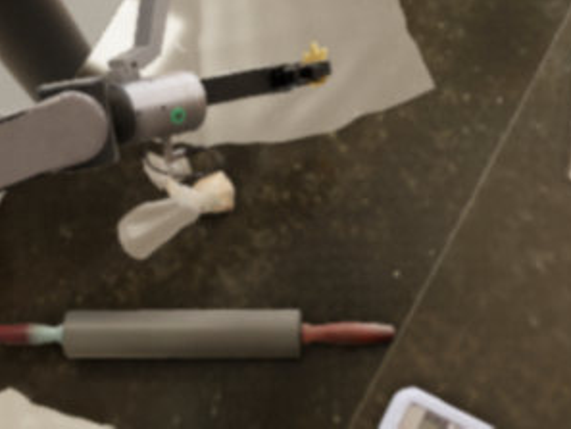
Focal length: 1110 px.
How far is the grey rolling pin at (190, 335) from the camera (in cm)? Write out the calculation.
True size ≈ 5.1 cm
Edges: (190, 309), (190, 357)
Apparent size = 357 − 309 = 48 px
Depth = focal length × true size ÷ apparent size = 1110 × 5.1 ÷ 48 = 117.9 cm
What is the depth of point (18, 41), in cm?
155.0
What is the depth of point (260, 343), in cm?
116.8
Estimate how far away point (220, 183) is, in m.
1.257
